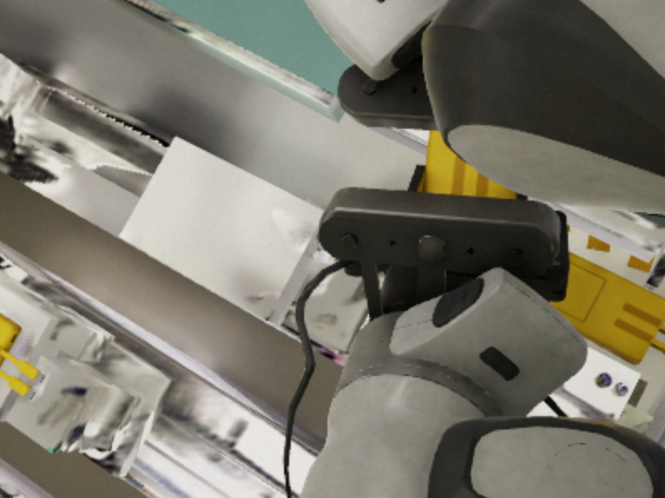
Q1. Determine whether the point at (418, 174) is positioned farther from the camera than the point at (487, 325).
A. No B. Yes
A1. B

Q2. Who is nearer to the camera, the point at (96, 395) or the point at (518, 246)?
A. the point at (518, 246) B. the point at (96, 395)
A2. A

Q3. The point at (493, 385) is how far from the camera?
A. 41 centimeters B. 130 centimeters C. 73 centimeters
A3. A

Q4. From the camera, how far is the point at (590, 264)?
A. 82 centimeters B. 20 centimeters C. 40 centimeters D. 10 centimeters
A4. A

